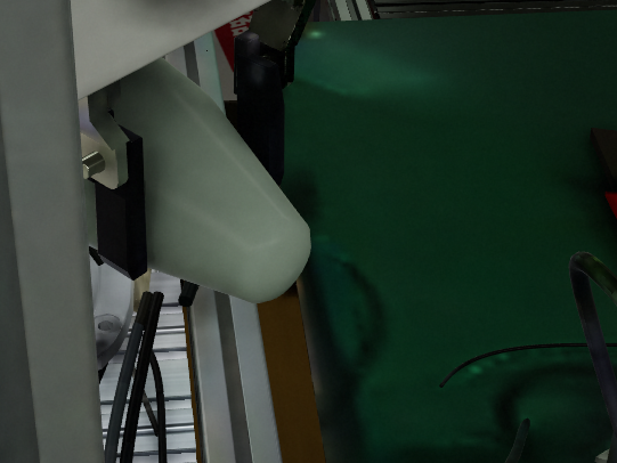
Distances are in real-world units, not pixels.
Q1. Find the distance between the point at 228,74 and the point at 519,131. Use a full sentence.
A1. The actual distance between the point at 228,74 and the point at 519,131 is close to 89.3 centimetres.

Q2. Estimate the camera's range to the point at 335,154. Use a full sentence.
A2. From the lens, the point at 335,154 is about 101.7 centimetres away.

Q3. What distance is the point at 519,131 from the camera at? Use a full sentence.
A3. Judging by eye, the point at 519,131 is 105.0 centimetres from the camera.

